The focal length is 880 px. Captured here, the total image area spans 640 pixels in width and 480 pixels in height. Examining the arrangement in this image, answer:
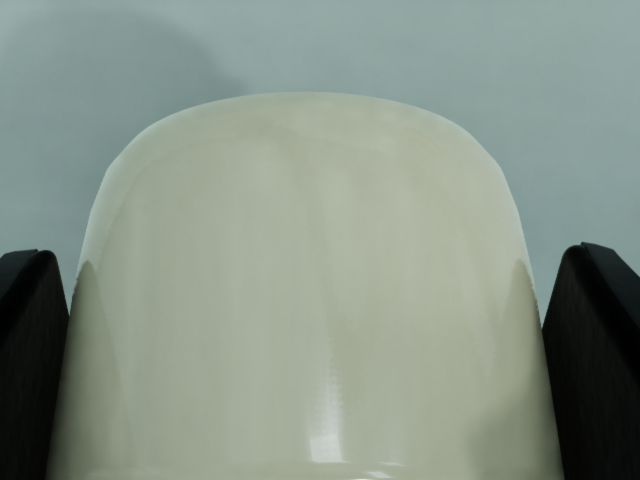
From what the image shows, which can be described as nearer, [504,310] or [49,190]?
[504,310]

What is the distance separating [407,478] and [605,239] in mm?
179

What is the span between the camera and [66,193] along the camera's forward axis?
0.819 ft

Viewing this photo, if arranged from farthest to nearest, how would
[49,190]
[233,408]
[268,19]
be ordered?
[49,190] > [268,19] > [233,408]

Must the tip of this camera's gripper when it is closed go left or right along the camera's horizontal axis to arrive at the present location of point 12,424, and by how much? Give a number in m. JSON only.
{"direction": "left", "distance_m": 0.028}

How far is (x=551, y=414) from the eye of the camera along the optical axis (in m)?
0.089

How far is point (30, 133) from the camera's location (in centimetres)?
24.2

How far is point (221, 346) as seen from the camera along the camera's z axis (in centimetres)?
7.6

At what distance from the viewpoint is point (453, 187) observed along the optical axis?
3.41 inches

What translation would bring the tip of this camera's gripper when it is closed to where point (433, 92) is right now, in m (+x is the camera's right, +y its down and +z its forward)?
(0.030, -0.047, 0.119)

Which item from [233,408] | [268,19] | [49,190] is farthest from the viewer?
[49,190]

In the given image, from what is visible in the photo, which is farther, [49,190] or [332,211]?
[49,190]

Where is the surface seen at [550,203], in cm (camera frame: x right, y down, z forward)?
(6.0, -1.0, 23.3)

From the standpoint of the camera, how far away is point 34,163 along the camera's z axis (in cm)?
24.6

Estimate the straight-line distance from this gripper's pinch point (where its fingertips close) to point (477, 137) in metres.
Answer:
0.136

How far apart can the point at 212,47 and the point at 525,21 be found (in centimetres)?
7.7

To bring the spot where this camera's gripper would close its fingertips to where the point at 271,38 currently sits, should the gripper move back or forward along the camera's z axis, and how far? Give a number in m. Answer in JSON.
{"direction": "forward", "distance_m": 0.118}

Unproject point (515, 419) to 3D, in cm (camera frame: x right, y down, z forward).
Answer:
(1.8, 1.6, 8.1)

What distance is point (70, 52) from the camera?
0.752 ft

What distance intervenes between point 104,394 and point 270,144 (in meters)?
0.028

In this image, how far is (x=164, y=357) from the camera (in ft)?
0.255

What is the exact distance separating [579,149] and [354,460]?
0.171m

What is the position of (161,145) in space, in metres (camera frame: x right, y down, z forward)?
(-0.016, -0.010, 0.089)

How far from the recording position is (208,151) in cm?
8.5

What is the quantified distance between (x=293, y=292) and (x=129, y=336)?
0.016 m

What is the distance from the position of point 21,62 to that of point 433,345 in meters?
0.187
